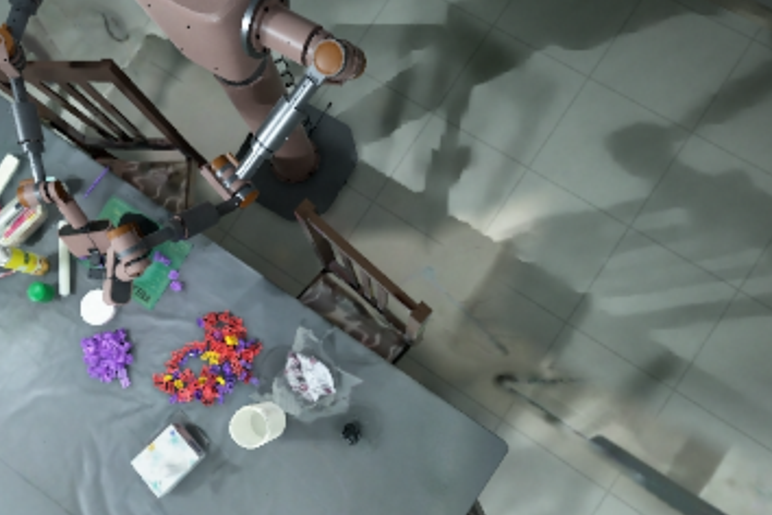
### width of the tissue box @ 173,450?
(A) 0.16 meters
(B) 0.26 meters
(C) 0.06 meters
(D) 0.10 meters
A

### Depth to the yellow spray can @ 35,262, please.
(A) 0.95 meters
(B) 1.61 meters
B

### Please estimate how far the yellow spray can @ 35,262 lies from the tissue box @ 173,450.
(A) 0.66 meters
(B) 0.40 meters
A

